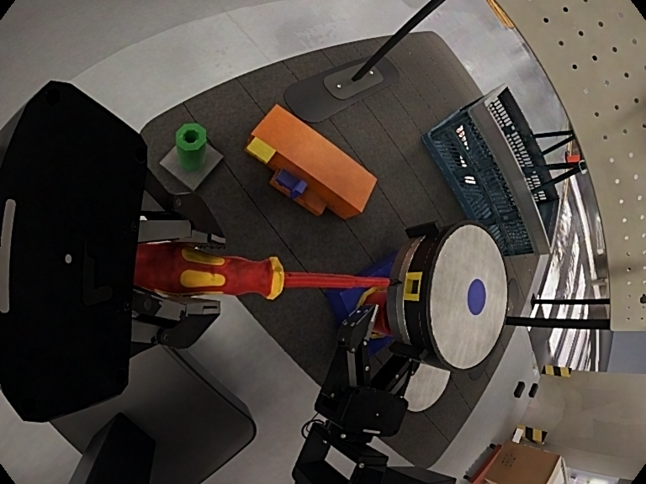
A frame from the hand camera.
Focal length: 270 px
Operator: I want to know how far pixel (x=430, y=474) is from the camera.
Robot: The z-distance from the camera to pixel (x=430, y=474) is 5.7 in.
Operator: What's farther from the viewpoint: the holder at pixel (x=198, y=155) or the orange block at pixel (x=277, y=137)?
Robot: Between the holder at pixel (x=198, y=155) and the orange block at pixel (x=277, y=137), the one lying at greater depth is the orange block.
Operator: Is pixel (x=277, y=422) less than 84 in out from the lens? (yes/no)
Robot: yes
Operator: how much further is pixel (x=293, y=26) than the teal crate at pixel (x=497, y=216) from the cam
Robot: The camera's distance to pixel (x=293, y=26) is greater than its distance to the teal crate at pixel (x=497, y=216) by 30.2 in.
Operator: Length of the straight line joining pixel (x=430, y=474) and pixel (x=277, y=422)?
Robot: The distance of pixel (x=430, y=474) from pixel (x=277, y=422) is about 38.5 in.
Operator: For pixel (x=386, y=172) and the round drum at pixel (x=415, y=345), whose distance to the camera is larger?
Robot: Of pixel (x=386, y=172) and the round drum at pixel (x=415, y=345), the one farther from the camera is pixel (x=386, y=172).
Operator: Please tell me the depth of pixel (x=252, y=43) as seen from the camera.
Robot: Along the camera's viewing axis, pixel (x=252, y=43) is 42.1 in out.
